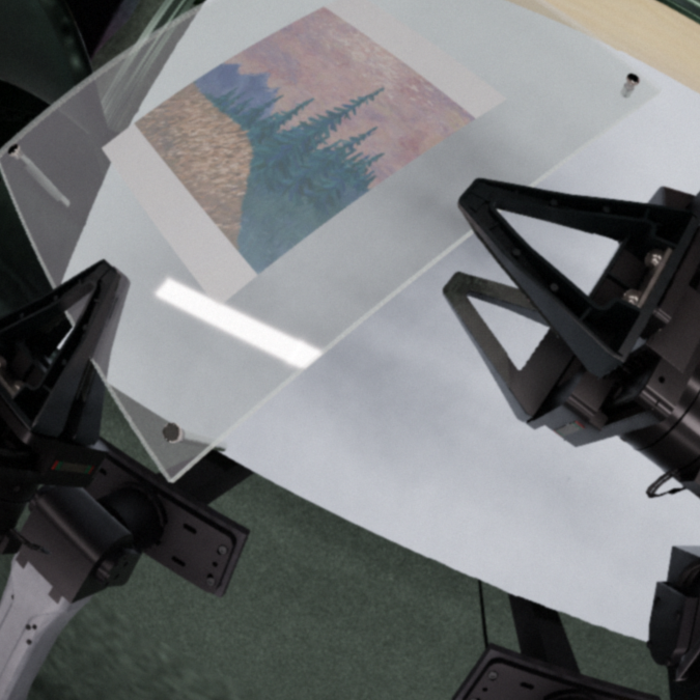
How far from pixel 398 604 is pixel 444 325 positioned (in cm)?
87.9

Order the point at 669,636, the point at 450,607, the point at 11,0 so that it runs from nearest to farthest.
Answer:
the point at 669,636 < the point at 11,0 < the point at 450,607

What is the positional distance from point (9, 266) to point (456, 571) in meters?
1.05

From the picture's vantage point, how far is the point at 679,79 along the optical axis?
38.5 centimetres

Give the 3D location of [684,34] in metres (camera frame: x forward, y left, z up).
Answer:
(0.381, -0.327, 0.327)

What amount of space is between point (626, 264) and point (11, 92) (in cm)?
129.2

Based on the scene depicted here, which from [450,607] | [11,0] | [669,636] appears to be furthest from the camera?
[450,607]

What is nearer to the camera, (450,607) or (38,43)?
(38,43)

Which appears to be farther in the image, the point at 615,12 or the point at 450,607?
the point at 450,607

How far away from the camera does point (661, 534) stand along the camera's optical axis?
38.1 centimetres

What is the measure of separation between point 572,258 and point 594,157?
9.4 cm

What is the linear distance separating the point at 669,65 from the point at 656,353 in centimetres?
42.2

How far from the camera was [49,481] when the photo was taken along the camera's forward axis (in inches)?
8.47

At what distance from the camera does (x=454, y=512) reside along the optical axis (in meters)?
0.42

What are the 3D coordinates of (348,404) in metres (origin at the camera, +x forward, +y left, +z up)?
(0.432, 0.001, -0.046)

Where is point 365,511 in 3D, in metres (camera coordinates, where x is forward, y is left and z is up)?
(0.431, -0.012, -0.138)

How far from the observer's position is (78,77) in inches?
16.35

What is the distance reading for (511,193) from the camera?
17.8cm

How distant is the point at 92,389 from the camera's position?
22.3 cm

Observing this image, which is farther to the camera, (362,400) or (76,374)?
(362,400)

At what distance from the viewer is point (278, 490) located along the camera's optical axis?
3.649ft

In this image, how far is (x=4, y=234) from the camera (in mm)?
734

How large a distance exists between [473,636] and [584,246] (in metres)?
0.98
